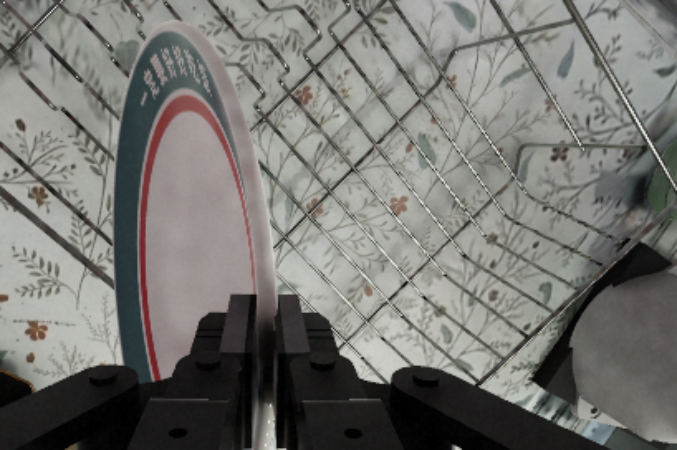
Q1. After a 15 centimeters push forward along its pointing axis, is the end effector still shy of the metal wire dish rack at column 533, row 335?
A1. yep

Q2. How much left-right adjustment before the fingers are lined up with the metal wire dish rack at column 533, row 335 in cm? Tell me briefly.
A2. 20.1 centimeters right, roughly.

